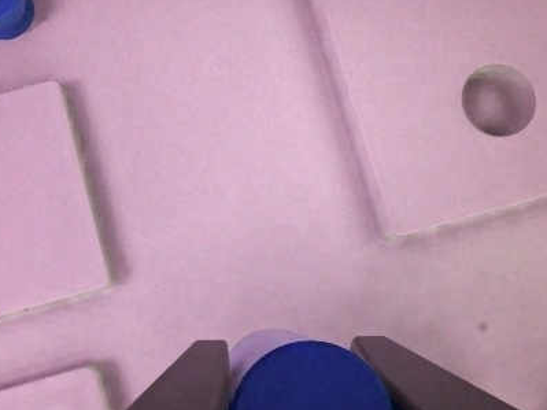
### In this picture, the blue short cylinder seen at column 8, row 21 is left of the gripper or right?
left

### In the gripper frame, how far must I translate up or down so I'm aligned with the blue short cylinder seen at column 8, row 21 in centimetres? Use signs: + is down.
-3.4

### How far does the TCP still need to travel forward to reach the level of the blue short cylinder seen at column 8, row 21 in centimetres?
10.4

